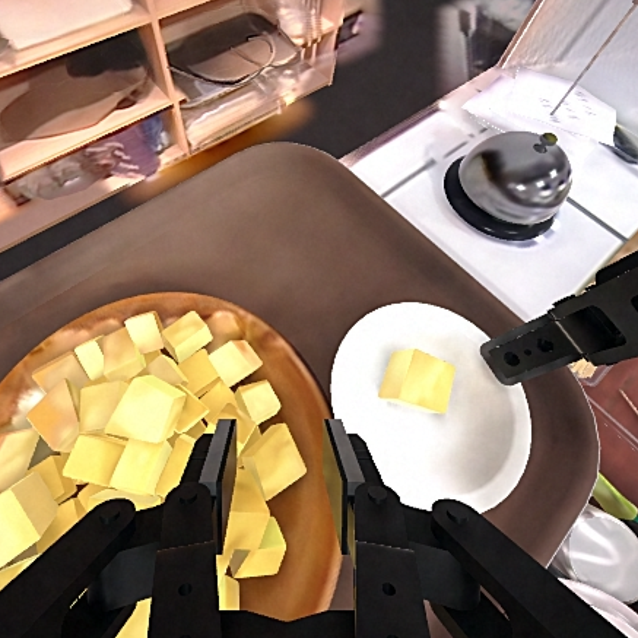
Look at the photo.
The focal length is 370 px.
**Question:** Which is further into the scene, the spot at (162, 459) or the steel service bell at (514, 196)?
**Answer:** The steel service bell at (514, 196)

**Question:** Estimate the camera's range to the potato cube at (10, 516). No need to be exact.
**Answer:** ~16 centimetres

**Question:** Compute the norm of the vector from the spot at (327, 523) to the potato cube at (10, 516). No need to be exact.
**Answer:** ~14 centimetres

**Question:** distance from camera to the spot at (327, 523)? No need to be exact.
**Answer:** ~20 centimetres

